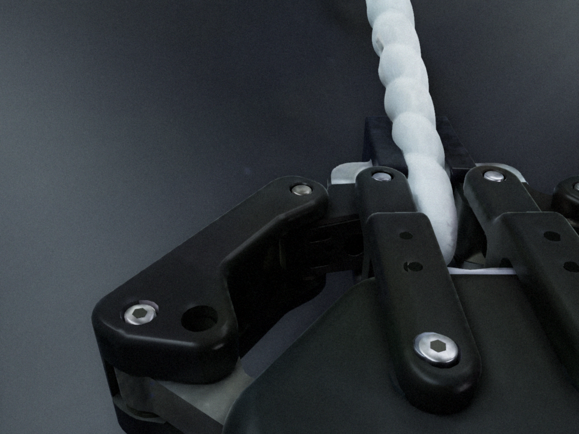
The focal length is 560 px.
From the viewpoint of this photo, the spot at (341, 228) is 0.123 m away.
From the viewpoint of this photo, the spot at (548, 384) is 0.079 m away.
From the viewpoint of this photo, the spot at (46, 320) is 0.164 m away.
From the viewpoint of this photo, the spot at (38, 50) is 0.222 m away.
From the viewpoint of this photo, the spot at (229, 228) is 0.109 m away.
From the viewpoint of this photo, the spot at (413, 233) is 0.099 m away.
